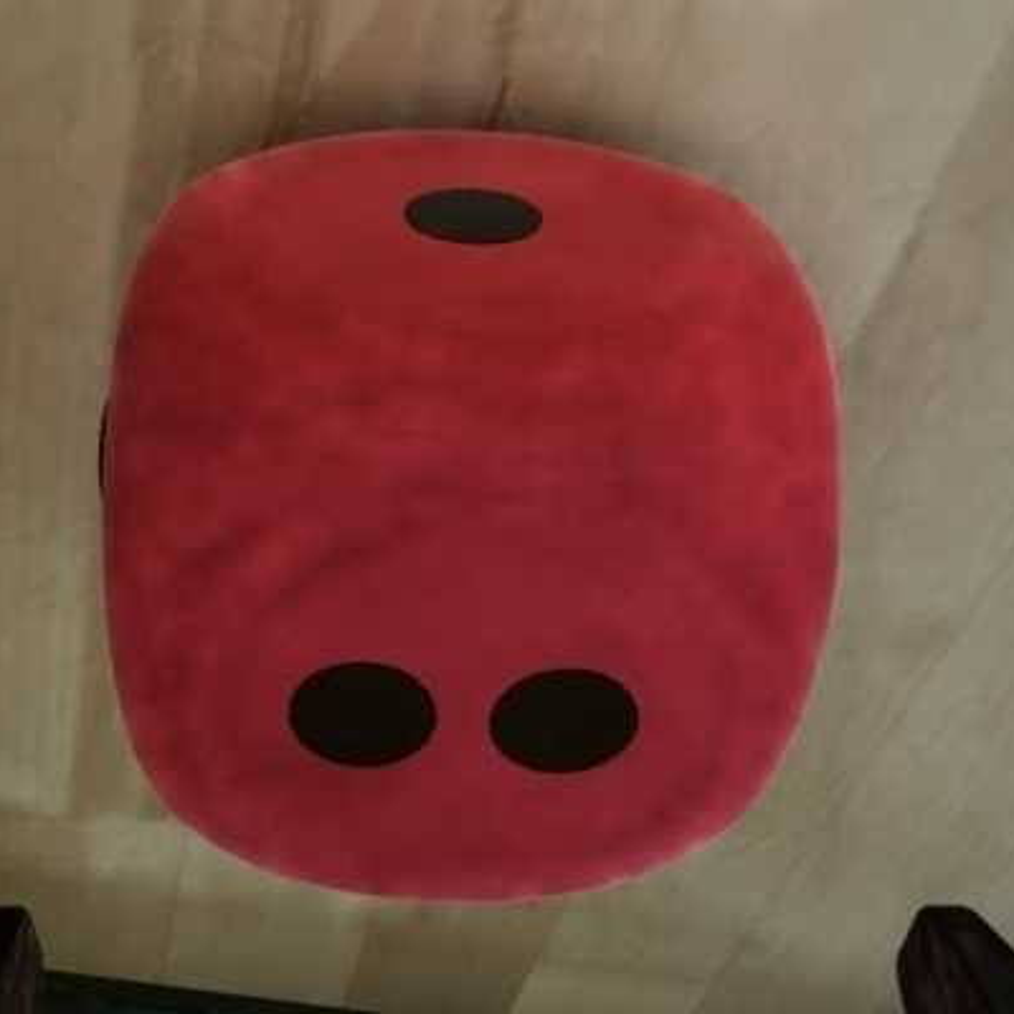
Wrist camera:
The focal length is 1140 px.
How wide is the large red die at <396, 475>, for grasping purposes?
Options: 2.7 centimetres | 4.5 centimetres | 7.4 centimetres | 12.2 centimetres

7.4 centimetres

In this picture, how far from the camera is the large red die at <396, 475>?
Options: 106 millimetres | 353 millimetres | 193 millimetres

106 millimetres

